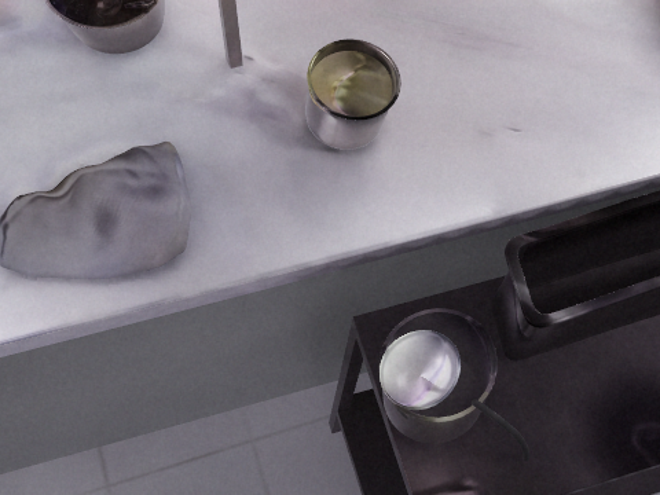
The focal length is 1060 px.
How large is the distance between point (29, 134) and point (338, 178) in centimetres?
44.2

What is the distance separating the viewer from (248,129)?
1.517m

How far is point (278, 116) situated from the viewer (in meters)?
1.529

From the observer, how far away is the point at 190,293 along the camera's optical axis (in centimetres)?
141.0

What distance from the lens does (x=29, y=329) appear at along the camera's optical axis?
1377 mm

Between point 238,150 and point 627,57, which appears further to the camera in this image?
point 627,57

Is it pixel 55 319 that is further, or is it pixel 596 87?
pixel 596 87

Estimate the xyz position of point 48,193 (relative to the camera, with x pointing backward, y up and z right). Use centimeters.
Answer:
(-142.7, 7.3, -38.0)

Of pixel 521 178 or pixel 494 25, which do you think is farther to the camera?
pixel 494 25

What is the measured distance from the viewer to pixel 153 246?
1.400 meters

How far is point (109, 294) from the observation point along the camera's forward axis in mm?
1403

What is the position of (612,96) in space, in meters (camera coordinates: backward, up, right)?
(-1.577, 0.224, 0.420)

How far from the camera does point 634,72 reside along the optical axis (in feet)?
5.240

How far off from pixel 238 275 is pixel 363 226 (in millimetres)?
187

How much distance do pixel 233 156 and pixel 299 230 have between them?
5.82 inches

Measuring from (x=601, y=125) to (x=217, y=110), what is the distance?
0.561 meters

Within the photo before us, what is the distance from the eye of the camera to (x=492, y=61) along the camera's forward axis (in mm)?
1590
